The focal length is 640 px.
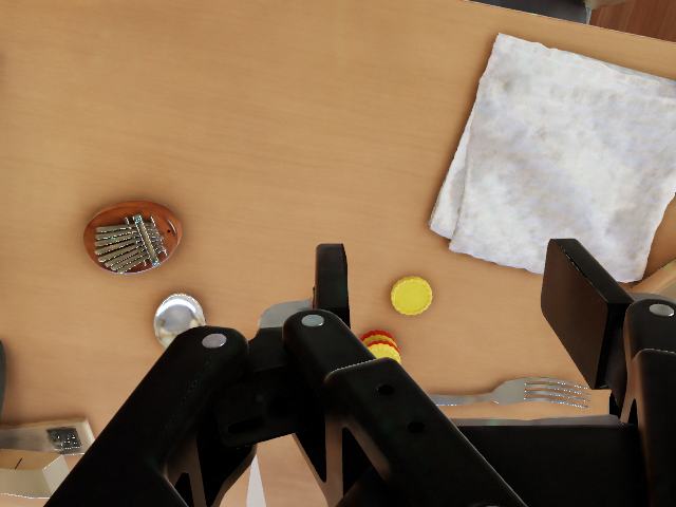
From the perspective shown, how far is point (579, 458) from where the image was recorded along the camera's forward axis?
90 millimetres

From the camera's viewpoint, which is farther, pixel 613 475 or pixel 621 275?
pixel 621 275

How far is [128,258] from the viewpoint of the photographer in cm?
47.4

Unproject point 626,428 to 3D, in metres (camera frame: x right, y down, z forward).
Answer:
(0.044, 0.026, 0.096)

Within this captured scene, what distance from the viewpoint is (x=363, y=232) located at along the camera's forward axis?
0.484 m

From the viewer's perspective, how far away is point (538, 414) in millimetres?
558

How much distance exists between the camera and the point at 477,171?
0.458 m

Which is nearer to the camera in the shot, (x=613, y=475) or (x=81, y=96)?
(x=613, y=475)

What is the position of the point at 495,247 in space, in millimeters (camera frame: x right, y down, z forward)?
(120, -4, 483)

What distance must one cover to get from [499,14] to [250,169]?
0.656 ft

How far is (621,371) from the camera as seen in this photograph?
129mm

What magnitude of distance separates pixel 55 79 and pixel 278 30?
0.515ft

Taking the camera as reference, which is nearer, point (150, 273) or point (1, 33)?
point (1, 33)

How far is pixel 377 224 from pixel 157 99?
0.594ft

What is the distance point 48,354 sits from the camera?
52.8 cm

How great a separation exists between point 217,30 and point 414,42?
132mm

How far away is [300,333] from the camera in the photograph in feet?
0.383
